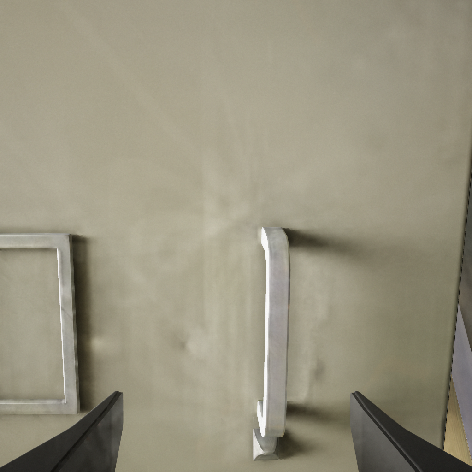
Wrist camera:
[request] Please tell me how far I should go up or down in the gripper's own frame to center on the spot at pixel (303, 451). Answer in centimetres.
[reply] down 5.5 centimeters
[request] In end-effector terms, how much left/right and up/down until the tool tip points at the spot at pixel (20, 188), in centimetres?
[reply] left 9.6 centimeters, up 7.7 centimeters
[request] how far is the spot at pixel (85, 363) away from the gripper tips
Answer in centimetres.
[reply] approx. 10.1 centimeters
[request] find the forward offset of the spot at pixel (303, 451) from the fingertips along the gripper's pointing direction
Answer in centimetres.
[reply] approx. 8.2 centimeters
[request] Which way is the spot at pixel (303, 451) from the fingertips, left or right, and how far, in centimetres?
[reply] right 3.4 centimeters
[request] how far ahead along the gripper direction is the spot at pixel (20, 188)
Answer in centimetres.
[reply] approx. 5.6 centimeters
